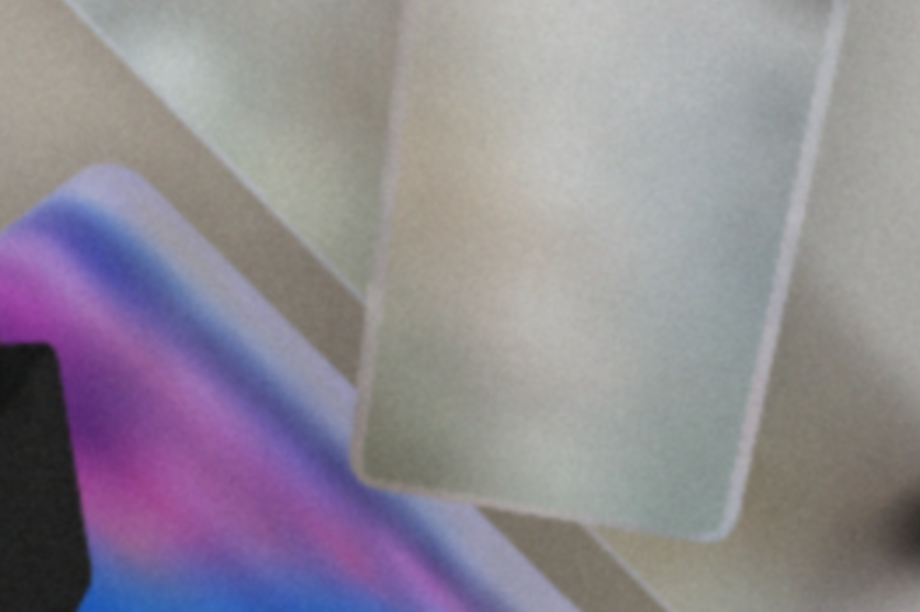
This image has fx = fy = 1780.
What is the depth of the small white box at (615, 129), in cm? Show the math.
Real size ≈ 3.6 cm
Endpoints: (392, 92), (814, 162)
Size in the image = √((814 − 392)² + (162 − 92)²) = 428 px
Depth = focal length × real size ÷ size in the image = 1780 × 3.6 ÷ 428 = 15.0 cm
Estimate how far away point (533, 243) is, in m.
0.152
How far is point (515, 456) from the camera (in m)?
0.160
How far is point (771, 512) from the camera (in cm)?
17.7
